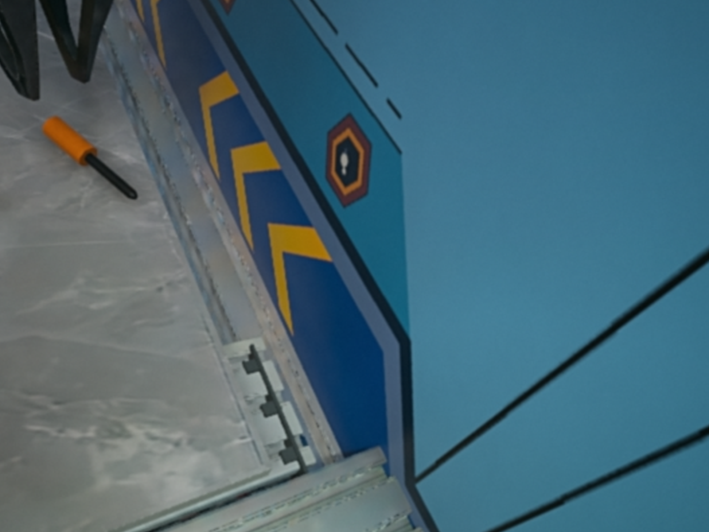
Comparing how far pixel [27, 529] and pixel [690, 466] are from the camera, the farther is pixel [27, 529].
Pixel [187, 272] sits 329mm from the camera.
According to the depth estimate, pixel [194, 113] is 487mm from the camera.
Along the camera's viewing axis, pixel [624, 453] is 171mm out.
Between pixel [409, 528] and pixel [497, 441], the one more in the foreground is pixel [497, 441].
